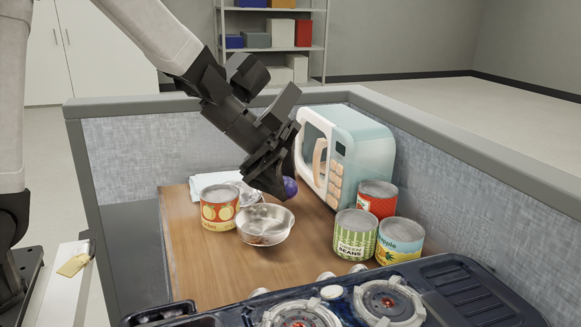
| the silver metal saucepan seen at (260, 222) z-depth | 63.4 cm |
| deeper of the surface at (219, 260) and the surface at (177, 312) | the surface at (219, 260) |
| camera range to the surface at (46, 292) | 47.2 cm |
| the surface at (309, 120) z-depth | 71.7 cm |
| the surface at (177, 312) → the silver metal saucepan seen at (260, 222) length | 24.7 cm |
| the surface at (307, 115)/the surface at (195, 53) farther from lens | the surface at (307, 115) |
